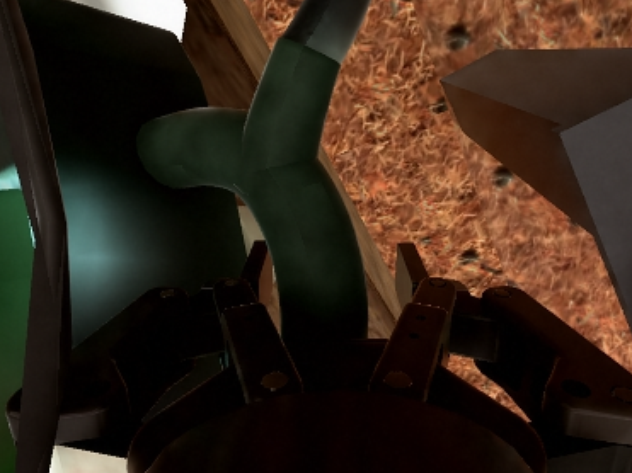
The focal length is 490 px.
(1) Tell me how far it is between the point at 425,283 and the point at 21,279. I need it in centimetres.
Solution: 12.7 cm.
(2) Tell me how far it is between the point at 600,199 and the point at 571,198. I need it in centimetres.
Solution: 24.9 cm.
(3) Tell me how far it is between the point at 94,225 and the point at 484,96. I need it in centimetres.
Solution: 61.1 cm.
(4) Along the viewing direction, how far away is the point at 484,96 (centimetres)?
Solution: 65.9 cm.
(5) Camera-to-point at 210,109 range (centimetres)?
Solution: 17.2 cm.
